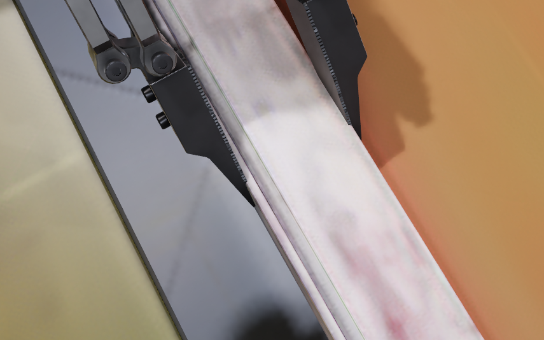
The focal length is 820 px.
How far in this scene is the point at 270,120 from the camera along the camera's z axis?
273mm

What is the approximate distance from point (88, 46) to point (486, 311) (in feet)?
0.512

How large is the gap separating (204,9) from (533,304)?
0.495 ft

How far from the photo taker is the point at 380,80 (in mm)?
300

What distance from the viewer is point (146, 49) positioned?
0.233 meters

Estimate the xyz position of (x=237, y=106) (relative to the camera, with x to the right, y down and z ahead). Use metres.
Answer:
(-0.012, -0.022, 0.275)

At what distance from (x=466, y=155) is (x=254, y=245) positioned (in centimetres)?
95.1

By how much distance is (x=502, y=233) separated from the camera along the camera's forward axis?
0.283 meters

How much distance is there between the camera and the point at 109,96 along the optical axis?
1.301 meters

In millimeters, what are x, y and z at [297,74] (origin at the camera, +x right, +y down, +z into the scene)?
(9, -32, 277)

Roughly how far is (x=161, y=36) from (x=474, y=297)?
0.135m

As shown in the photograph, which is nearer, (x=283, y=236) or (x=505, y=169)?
(x=283, y=236)

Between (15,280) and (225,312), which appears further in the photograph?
(225,312)

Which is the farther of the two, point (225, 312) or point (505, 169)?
point (225, 312)

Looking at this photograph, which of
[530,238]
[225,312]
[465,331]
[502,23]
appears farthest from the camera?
[225,312]

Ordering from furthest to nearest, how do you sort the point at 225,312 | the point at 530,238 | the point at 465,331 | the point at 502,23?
the point at 225,312 > the point at 502,23 > the point at 530,238 > the point at 465,331

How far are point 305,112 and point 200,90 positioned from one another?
0.043 meters

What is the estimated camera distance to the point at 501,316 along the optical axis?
0.275m

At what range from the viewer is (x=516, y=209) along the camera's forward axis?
0.935 ft

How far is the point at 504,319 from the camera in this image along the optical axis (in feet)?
0.903

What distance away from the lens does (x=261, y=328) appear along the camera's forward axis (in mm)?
1197

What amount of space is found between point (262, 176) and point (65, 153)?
8.4 cm

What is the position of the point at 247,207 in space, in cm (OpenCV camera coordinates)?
(-3.7, 5.7, 124.5)
